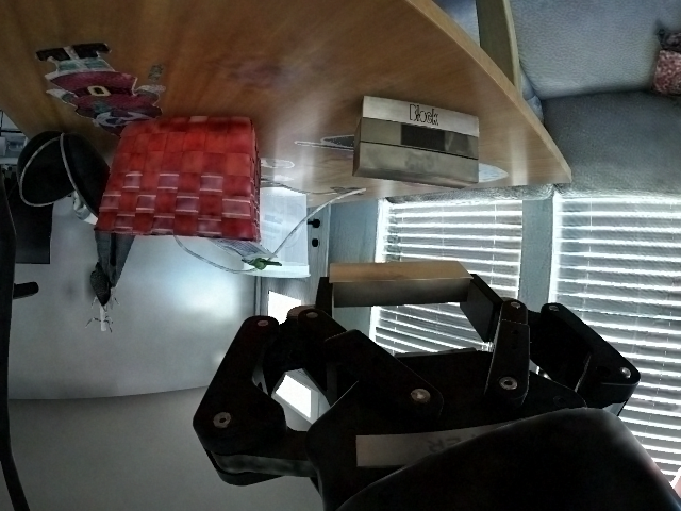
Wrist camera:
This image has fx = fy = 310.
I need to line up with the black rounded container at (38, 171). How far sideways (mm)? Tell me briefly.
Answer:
From here, 353 mm left.
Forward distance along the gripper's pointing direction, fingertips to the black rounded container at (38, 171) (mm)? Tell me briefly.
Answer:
About 71 mm.
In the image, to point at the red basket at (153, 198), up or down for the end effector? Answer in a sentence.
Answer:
Head up to aim at the red basket at (153, 198).
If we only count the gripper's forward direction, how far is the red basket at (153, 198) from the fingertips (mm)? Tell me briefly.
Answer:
About 34 mm, forward only.
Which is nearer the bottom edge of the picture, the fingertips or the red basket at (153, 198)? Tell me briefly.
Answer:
The fingertips are closer to the bottom edge than the red basket at (153, 198).
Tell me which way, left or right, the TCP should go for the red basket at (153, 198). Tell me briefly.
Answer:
The red basket at (153, 198)? left.
